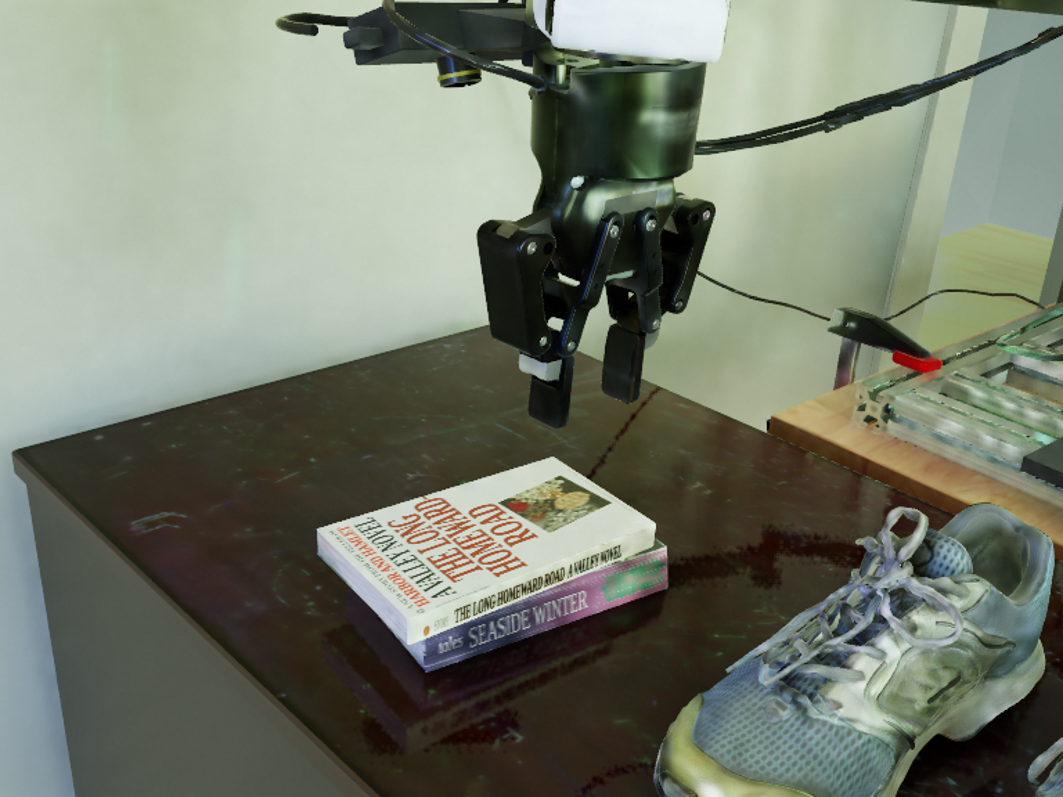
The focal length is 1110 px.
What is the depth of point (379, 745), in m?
0.562
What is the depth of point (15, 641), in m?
0.908
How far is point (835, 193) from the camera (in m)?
1.582
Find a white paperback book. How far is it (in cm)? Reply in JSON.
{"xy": [432, 572], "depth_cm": 62.5}
